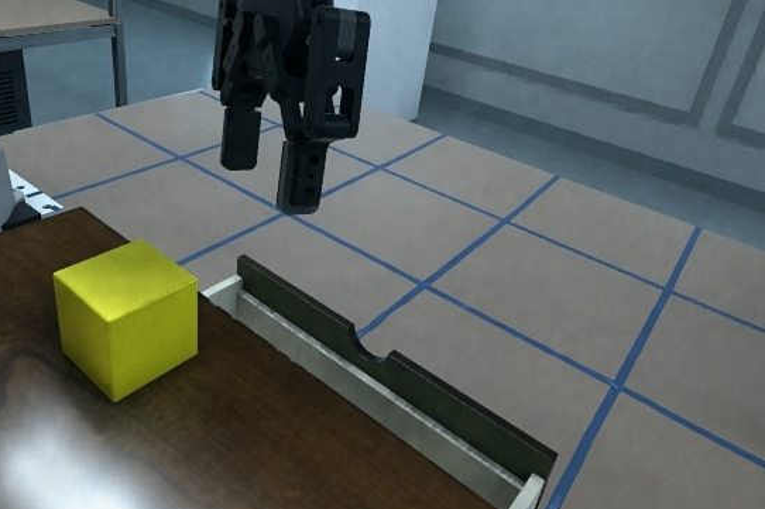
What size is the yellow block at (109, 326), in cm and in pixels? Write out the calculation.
Real size: about 7.5 cm
Edges: (62, 346), (197, 292)
Apparent size = sqrt((197 - 62)^2 + (346 - 292)^2) = 145 px
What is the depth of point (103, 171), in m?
0.94
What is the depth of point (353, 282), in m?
0.75
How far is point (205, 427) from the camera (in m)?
0.28
